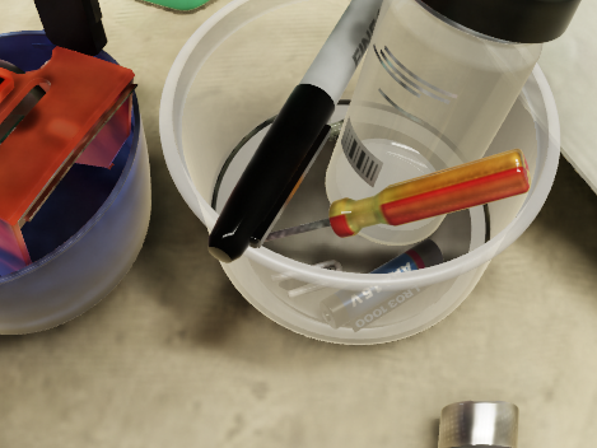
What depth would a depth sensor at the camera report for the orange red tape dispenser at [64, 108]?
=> 15.1 centimeters.
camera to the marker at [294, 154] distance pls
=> 14.5 centimeters.
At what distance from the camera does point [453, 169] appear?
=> 16.2 centimeters.
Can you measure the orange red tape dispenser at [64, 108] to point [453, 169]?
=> 10.5 centimeters.
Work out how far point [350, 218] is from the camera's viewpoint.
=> 17.9 centimeters.
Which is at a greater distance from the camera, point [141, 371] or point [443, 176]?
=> Point [141, 371].
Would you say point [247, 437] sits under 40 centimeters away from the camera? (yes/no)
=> Yes.
